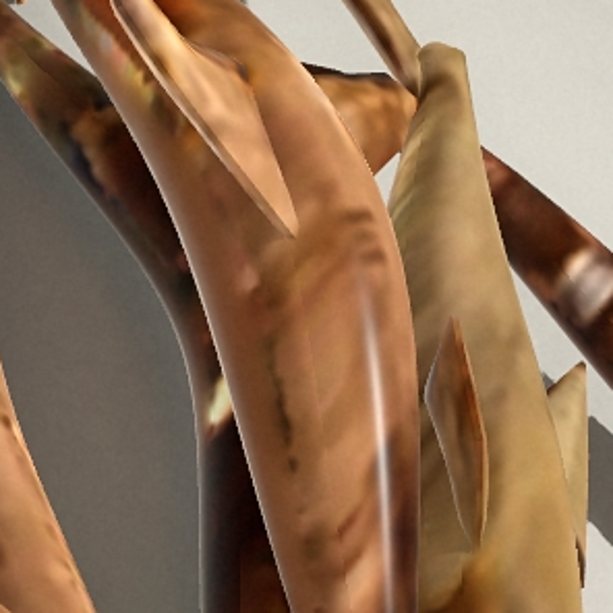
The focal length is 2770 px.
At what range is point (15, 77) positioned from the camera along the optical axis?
0.44 metres

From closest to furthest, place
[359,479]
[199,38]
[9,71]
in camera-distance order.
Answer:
[359,479] < [199,38] < [9,71]

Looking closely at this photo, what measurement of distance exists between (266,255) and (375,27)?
0.285 feet

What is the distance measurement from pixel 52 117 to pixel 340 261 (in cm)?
6.9

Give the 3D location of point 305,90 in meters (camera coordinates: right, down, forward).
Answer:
(0.000, -0.031, 0.399)

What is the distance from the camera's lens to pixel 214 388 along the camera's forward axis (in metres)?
0.41

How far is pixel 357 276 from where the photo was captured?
38.5 centimetres

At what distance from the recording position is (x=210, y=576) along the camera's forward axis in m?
0.39

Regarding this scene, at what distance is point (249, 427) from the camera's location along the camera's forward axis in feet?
1.26

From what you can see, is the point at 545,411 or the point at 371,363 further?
the point at 545,411

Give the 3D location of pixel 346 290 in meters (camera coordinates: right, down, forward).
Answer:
(0.006, -0.002, 0.384)

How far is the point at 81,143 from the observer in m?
0.43

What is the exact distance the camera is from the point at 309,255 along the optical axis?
15.13 inches

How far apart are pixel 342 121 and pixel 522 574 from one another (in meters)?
0.07

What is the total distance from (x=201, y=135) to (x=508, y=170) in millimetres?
104

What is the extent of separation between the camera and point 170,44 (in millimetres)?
370

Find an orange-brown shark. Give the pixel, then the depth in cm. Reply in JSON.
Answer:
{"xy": [307, 255], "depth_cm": 38.4}
